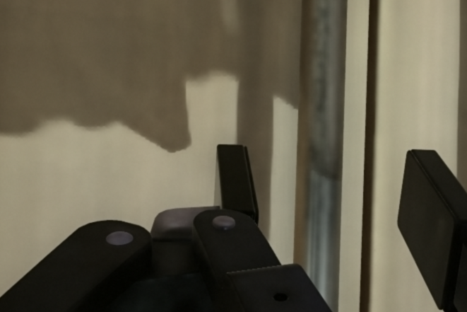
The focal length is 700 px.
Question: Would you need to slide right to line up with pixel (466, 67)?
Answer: yes

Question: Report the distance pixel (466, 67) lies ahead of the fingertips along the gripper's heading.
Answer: 7.6 cm

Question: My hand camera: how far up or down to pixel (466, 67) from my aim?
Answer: up 0.6 cm

